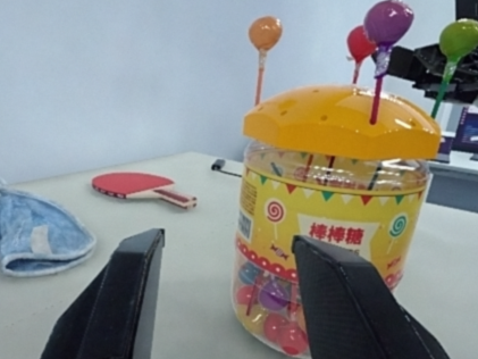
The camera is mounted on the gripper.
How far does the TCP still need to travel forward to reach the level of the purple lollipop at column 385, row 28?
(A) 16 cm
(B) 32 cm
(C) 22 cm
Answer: (A) 16 cm
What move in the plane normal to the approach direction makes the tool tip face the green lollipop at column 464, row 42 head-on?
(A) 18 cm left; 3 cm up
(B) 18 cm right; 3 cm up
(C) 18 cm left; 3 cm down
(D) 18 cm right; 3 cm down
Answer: (B) 18 cm right; 3 cm up
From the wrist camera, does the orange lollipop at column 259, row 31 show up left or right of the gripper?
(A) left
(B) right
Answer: (B) right
